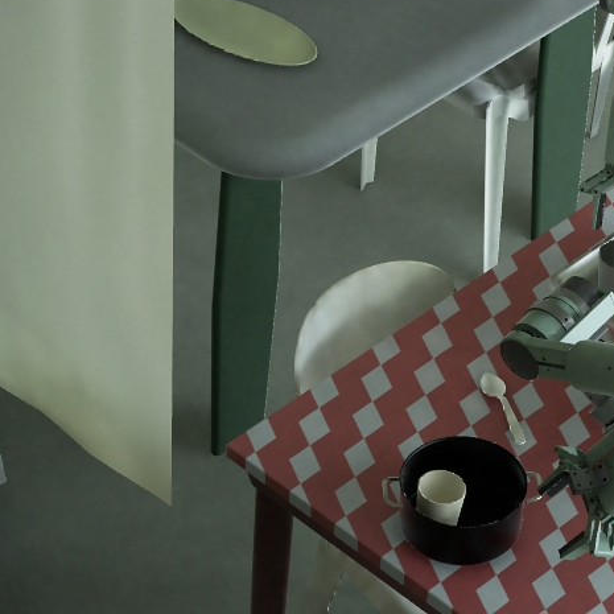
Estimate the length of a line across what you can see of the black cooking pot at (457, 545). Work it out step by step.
Actual span ≈ 18.8 cm
Edges: (407, 456), (514, 542)
Span in pixels = √((514 - 407)² + (542 - 456)²) = 137 px
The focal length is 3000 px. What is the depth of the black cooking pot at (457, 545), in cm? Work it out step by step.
Depth = focal length × actual span / span in pixels = 3000 × 18.8 / 137 = 411.7 cm
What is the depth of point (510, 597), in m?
4.036
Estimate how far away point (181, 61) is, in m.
4.875
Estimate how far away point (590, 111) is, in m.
6.066
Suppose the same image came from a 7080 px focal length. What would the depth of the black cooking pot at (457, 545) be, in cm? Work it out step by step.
Depth = focal length × actual span / span in pixels = 7080 × 18.8 / 137 = 971.6 cm
